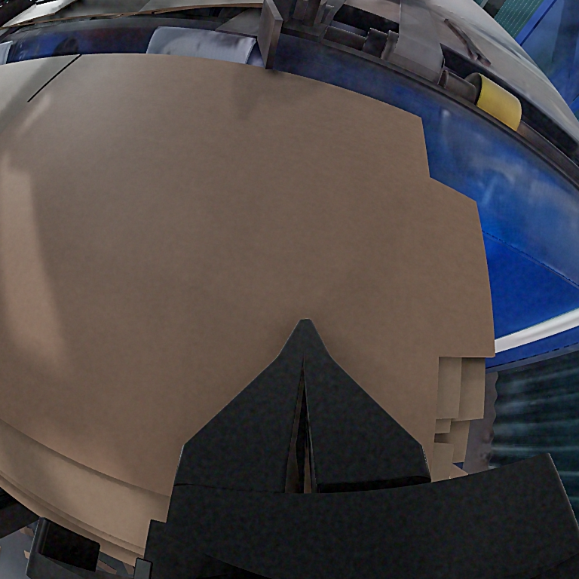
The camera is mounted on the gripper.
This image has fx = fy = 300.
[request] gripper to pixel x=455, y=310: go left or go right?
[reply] The answer is right.
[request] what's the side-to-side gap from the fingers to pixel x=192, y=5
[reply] That's 0.127 meters left.
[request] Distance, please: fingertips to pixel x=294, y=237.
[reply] It's 0.045 meters.
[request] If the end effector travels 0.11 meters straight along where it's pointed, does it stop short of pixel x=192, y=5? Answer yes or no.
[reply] yes
